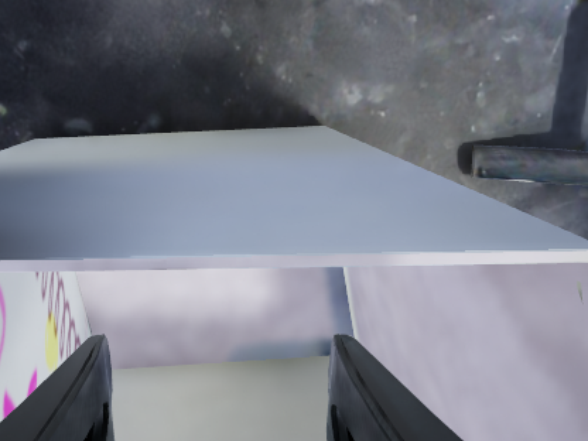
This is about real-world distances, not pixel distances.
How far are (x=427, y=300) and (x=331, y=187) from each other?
0.06 m

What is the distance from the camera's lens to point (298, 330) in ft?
0.78

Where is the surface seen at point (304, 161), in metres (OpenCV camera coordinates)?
(0.002, -0.017, 0.135)

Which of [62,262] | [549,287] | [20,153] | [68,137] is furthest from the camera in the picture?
[68,137]

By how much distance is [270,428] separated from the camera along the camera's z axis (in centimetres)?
19.6

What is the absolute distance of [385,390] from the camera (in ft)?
0.27

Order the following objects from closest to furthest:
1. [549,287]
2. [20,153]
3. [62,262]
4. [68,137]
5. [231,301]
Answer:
[62,262], [549,287], [20,153], [68,137], [231,301]

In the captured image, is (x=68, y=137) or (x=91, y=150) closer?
(x=91, y=150)

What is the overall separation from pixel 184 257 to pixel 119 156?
0.09 metres

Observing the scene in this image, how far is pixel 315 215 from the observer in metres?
0.09

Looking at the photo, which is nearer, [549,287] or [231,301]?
[549,287]

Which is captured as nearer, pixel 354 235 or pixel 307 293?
pixel 354 235

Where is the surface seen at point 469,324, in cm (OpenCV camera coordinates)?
(3.9, 2.3, 12.5)

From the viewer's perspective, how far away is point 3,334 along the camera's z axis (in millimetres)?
139

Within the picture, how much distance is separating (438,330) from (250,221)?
8.1 centimetres

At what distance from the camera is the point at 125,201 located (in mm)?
91

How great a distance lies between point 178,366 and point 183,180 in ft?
0.49

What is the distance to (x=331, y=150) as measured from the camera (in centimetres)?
15.3

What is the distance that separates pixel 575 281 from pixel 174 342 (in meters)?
0.18

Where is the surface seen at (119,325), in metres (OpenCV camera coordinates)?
(-0.084, 0.050, 0.221)

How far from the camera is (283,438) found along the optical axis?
192mm

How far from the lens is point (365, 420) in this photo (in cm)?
7.7
